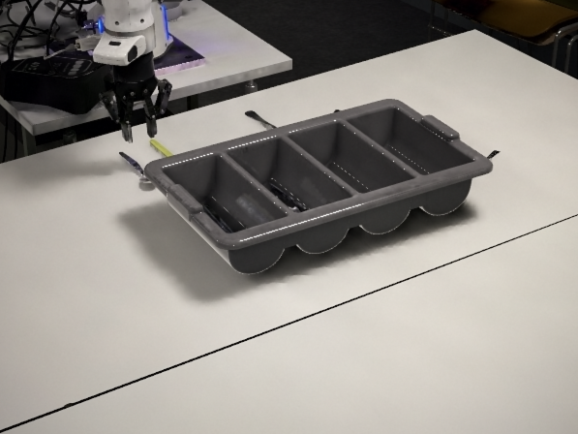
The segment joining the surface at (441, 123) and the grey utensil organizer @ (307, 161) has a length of 0.27 m.
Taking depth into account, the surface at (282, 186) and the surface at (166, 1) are 0.39 m apart.
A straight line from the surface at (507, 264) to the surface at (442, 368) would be 0.31 m long.
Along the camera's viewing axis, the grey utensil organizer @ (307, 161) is 2.42 m out.
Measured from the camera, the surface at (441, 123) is 2.50 m away.
